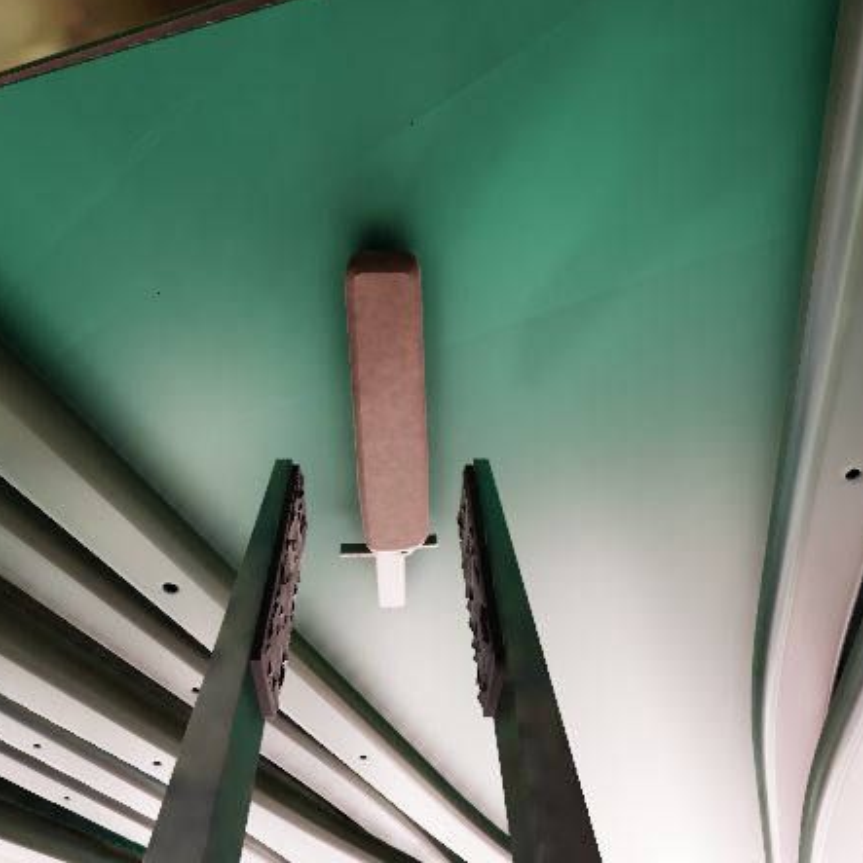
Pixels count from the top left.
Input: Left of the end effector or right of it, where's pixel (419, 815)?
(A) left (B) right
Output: (B)
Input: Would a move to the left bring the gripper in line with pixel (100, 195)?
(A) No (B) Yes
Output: (B)
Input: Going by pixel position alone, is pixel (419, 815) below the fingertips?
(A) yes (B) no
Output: (A)
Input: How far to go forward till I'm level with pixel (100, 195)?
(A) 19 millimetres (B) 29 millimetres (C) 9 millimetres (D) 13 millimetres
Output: (B)
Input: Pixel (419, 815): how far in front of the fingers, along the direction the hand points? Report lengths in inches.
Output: 0.6 inches
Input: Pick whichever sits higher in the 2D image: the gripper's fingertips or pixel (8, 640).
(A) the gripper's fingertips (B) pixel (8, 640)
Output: (A)
